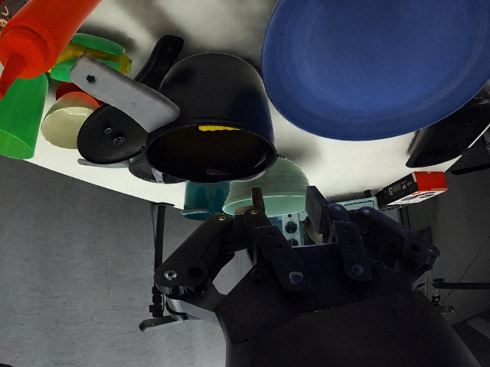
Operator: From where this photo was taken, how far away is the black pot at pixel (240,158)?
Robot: Roughly 9.4 inches
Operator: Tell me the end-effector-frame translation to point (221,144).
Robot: Left by 2.3 inches, up by 0.8 inches and forward by 3.7 inches
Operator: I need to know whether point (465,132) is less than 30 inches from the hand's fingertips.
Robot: Yes
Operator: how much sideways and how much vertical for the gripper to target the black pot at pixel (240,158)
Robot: Left by 1.4 inches and up by 0.3 inches
